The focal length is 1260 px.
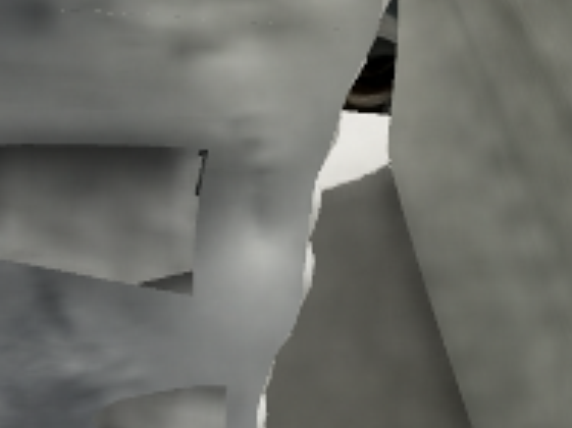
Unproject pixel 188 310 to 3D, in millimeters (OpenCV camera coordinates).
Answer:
(-13, 13, 166)

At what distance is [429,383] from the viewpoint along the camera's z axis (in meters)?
0.43

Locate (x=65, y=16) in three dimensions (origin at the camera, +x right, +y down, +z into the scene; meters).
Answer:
(-0.022, -0.020, 0.125)

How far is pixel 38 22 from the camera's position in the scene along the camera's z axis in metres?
0.12

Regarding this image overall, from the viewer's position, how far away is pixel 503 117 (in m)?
0.35

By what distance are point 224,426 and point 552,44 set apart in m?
0.16

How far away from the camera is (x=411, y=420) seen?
41.7 cm

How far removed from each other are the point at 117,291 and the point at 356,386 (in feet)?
0.89

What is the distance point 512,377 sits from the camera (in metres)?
0.36

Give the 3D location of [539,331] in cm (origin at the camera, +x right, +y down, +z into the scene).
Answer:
(6.5, 3.1, 33.4)

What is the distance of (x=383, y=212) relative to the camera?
0.51 meters

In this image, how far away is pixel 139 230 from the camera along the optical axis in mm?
144

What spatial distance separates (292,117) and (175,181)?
0.050 ft

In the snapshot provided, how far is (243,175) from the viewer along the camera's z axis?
0.500ft

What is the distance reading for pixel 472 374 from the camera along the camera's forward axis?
0.40m
